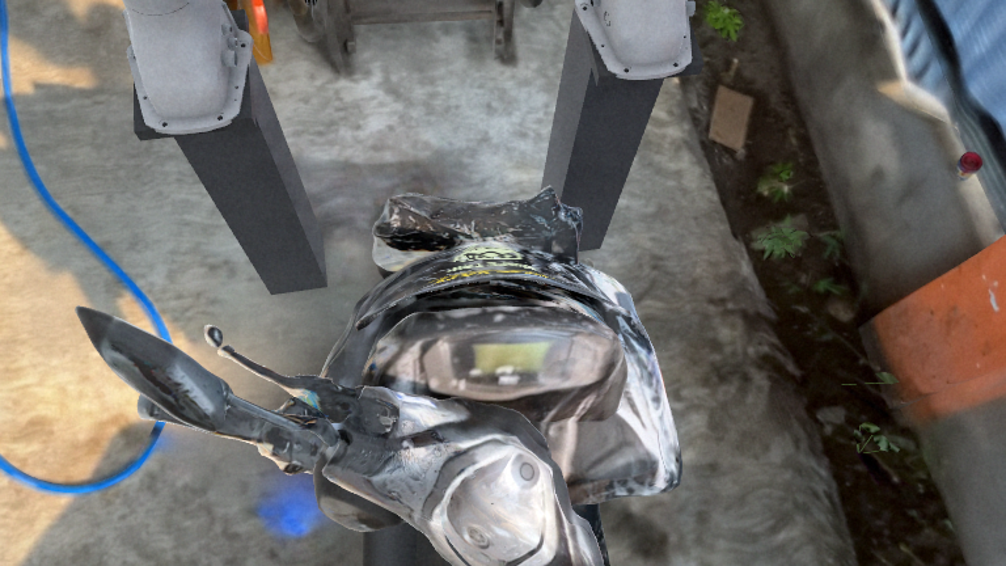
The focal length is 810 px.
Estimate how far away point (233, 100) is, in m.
1.210
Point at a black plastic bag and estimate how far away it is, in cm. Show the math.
Position in the image: (417, 229)
Edge pixels: (374, 237), (582, 223)
Span in pixels = sqrt((582 - 374)^2 + (237 - 223)^2) = 208 px
True span ≈ 27.4 cm
Depth = focal length * true span / span in pixels = 810 * 27.4 / 208 = 106.7 cm
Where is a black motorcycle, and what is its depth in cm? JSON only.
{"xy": [559, 412], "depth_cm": 95.3}
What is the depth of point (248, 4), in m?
2.124
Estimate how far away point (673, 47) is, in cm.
124.9
